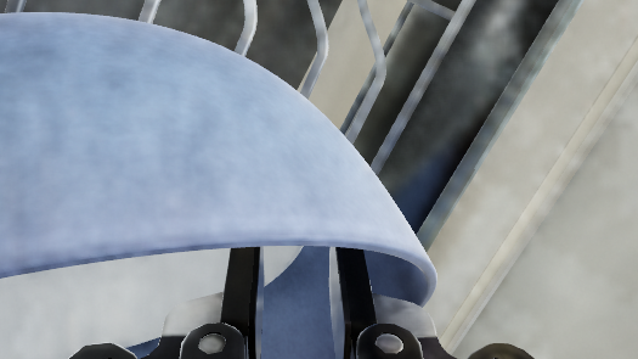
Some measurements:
Prompt: Give me the range from the camera to the spot at 354,323. A rough figure will do. Reply in plain English.
Response: 5 inches.

Prompt: How far would I have to move to get from the spot at 405,23 to the spot at 257,110 in a straight line? A rough figure will do. Reply in plain English.
Response: roughly 6 inches

Prompt: Pick the farther one: the spot at 538,66 or the spot at 130,90. Reply in plain English.
Response: The spot at 538,66 is more distant.

Prompt: Of the spot at 257,110 and the spot at 384,170, which lies nearer to the camera? Reply in plain English.
Response: the spot at 257,110

Prompt: camera to the spot at 58,121 distance pls
A rough figure will do. Reply in plain English.
Response: Looks like 3 inches.

